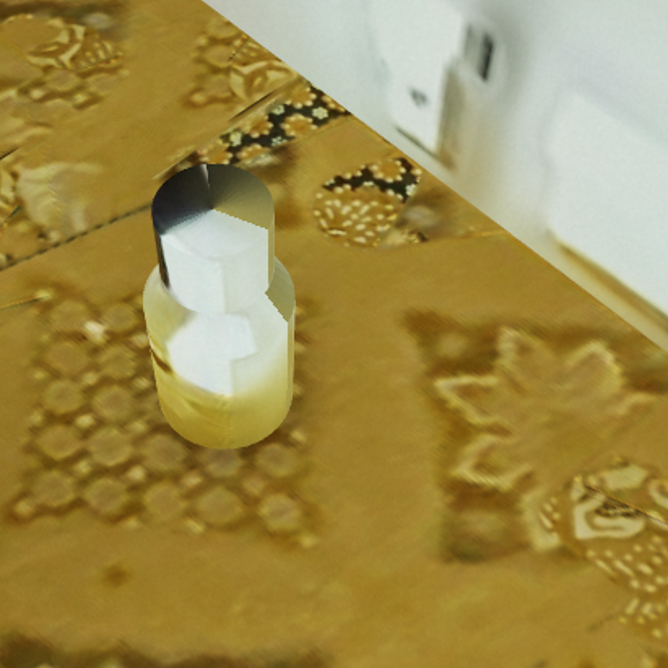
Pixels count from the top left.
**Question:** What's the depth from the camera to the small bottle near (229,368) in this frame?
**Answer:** approx. 0.235 m

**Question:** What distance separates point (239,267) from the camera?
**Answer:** approx. 0.216 m

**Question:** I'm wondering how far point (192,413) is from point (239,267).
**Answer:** approx. 0.049 m

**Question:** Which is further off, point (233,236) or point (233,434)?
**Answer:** point (233,434)

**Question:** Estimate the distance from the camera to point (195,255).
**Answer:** approx. 0.211 m

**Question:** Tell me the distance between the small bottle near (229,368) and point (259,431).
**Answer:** approx. 0.031 m

